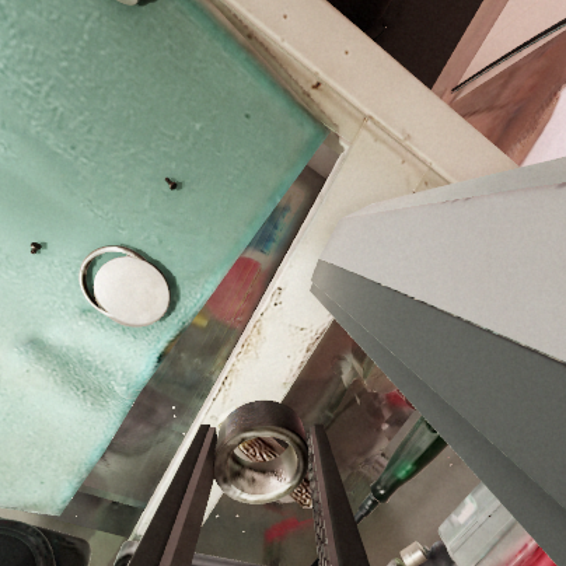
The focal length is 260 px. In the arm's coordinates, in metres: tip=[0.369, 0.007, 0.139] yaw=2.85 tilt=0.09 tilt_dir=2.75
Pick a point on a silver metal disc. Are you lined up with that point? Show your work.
Silver metal disc: at (142, 282)
Where the gripper would land: (260, 383)
Offset right in the image: about -0.062 m
Offset up in the image: about 0.070 m
Image right, in the arm's axes = (cos(yaw), sin(yaw)) = (cos(2.85), sin(2.85)) = (-0.958, 0.287)
Image up, in the arm's axes = (-sin(yaw), cos(yaw)) = (-0.287, -0.958)
Move = offset right * image right + offset up * image up = -0.062 * (-0.958, 0.287) + 0.070 * (-0.287, -0.958) = (0.039, -0.085) m
New position = tip + move = (0.369, 0.007) + (0.039, -0.085) = (0.408, -0.078) m
Distance to move = sqrt(0.039^2 + (-0.085)^2) = 0.094 m
Lined up (within 0.02 m)? 0.094 >= 0.02, so no
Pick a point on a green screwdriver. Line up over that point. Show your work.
Green screwdriver: at (425, 446)
Where the gripper would land: (260, 383)
Offset right in the image: about 0.109 m
Offset up in the image: about -0.043 m
Image right, in the arm's axes = (cos(yaw), sin(yaw)) = (cos(2.85), sin(2.85)) = (-0.958, 0.287)
Image up, in the arm's axes = (-sin(yaw), cos(yaw)) = (-0.287, -0.958)
Move = offset right * image right + offset up * image up = 0.109 * (-0.958, 0.287) + (-0.043) * (-0.287, -0.958) = (-0.092, 0.072) m
New position = tip + move = (0.369, 0.007) + (-0.092, 0.072) = (0.277, 0.079) m
Distance to move = sqrt((-0.092)^2 + 0.072^2) = 0.117 m
Lined up before the move (within 0.02 m)? 0.117 >= 0.02, so no
